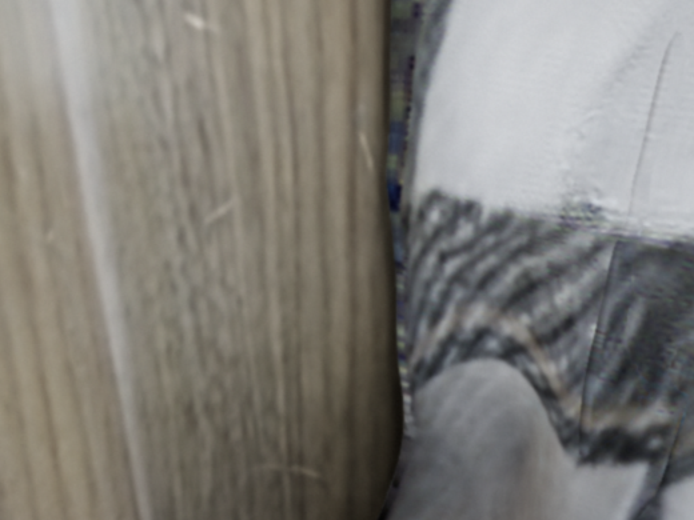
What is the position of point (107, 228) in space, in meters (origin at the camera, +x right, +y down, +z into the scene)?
(-0.052, -0.007, 0.143)

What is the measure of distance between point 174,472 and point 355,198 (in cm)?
8.1

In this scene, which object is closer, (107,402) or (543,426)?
(543,426)

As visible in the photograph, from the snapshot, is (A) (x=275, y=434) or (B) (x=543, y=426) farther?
(A) (x=275, y=434)

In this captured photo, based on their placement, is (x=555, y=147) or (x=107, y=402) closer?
(x=555, y=147)

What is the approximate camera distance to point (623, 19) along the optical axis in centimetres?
12.9

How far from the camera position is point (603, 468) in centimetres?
12.0

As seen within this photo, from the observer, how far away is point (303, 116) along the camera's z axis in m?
0.148

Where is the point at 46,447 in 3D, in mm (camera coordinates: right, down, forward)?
(-70, 43, 152)

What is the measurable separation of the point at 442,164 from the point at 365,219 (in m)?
0.030

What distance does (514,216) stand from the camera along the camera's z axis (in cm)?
13.1

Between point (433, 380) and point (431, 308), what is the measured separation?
0.016 m

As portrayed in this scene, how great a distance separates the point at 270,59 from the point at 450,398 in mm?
84

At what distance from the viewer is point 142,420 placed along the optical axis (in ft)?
0.512

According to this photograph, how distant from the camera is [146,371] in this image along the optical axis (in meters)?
0.153

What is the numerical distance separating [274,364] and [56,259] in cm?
5.5

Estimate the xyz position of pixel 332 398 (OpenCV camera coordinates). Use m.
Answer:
(-0.004, 0.035, 0.168)

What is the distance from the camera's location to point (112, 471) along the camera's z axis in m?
0.157

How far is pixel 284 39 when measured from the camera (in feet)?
0.469

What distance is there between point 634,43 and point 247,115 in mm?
79

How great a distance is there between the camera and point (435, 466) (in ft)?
0.501
